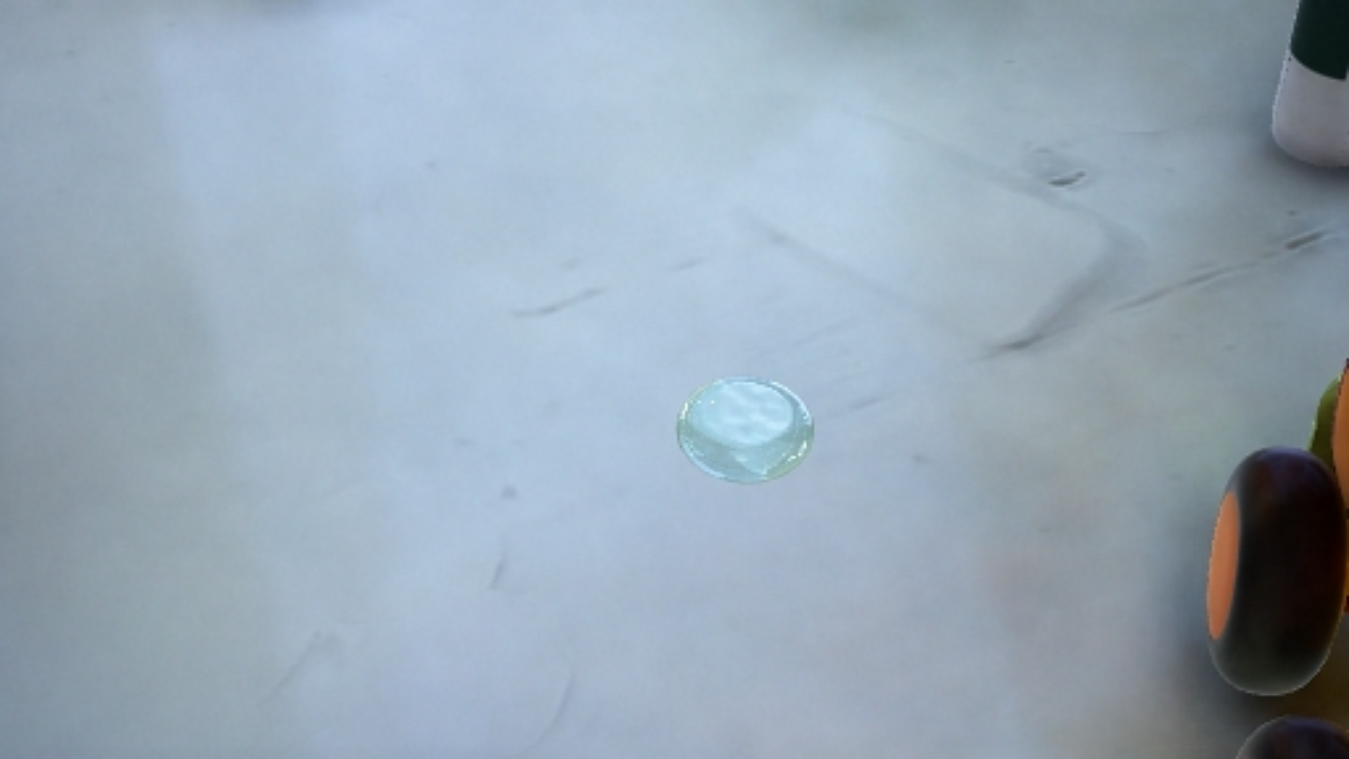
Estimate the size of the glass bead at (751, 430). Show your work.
Physical size ≈ 1.8 cm
Endpoints: (677, 430), (814, 430)
Apparent size = 814 - 677 = 137 px
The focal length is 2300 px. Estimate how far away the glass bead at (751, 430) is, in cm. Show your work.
Depth = focal length * physical size / apparent size = 2300 * 1.8 / 137 = 30.2 cm
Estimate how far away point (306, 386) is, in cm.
32.2
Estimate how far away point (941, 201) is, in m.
0.36
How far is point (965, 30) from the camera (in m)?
0.40
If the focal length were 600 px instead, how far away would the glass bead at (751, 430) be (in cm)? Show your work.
Depth = focal length * physical size / apparent size = 600 * 1.8 / 137 = 7.9 cm
